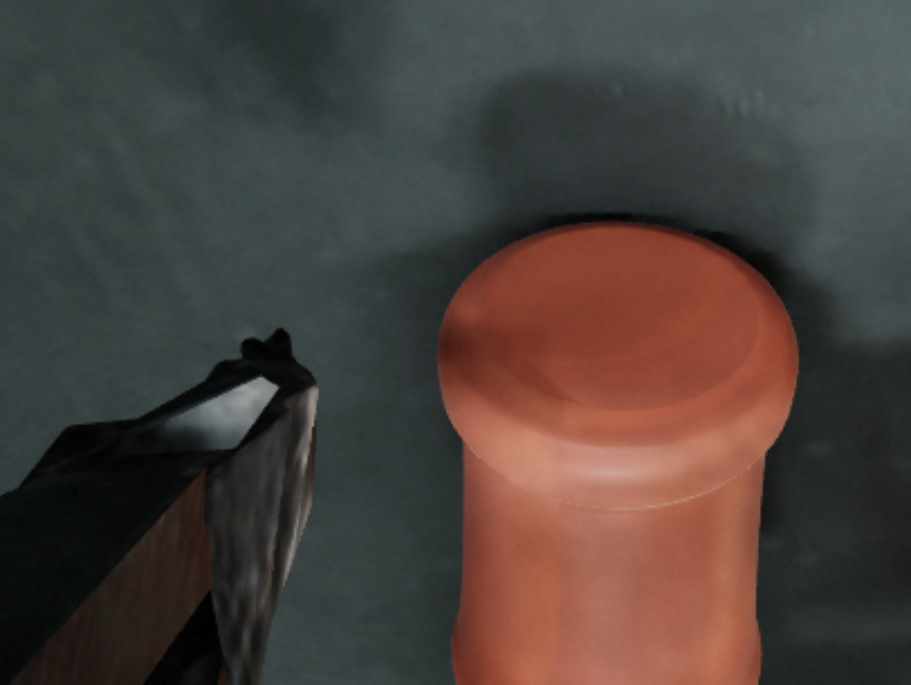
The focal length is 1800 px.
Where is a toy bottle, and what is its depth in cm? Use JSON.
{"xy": [609, 358], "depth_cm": 14.2}
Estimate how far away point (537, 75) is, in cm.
15.4
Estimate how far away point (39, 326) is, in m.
0.189
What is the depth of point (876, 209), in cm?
15.2
